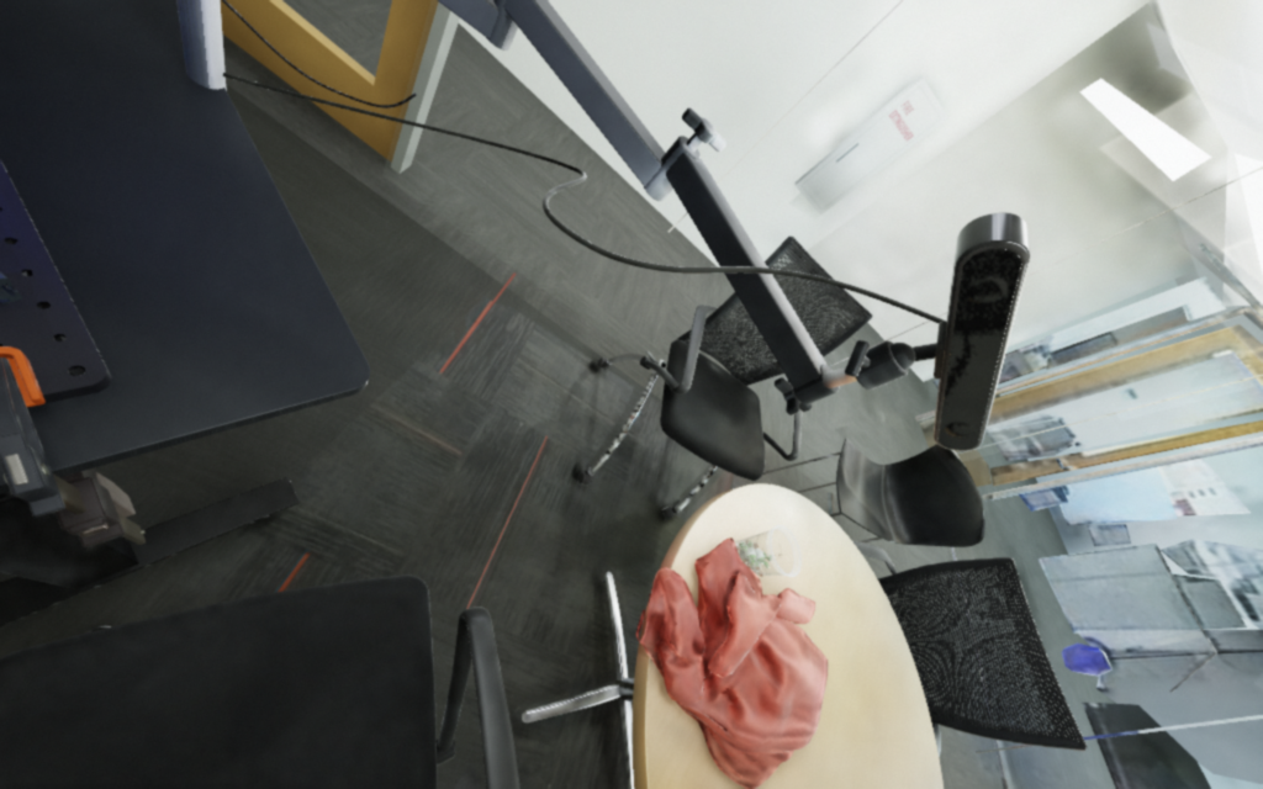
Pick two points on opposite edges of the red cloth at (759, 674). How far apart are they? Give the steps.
True size ≈ 33.1 cm
Edges: (698, 584), (807, 744)
Apparent size = √((807 - 698)² + (744 - 584)²) = 194 px
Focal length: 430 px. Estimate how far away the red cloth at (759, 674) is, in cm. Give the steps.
Depth = focal length · true size / apparent size = 430 · 33.1 / 194 = 73.4 cm
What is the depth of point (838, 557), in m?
1.112
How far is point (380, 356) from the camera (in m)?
1.327
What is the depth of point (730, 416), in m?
1.510
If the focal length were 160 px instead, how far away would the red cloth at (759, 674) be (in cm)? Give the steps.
Depth = focal length · true size / apparent size = 160 · 33.1 / 194 = 27.3 cm
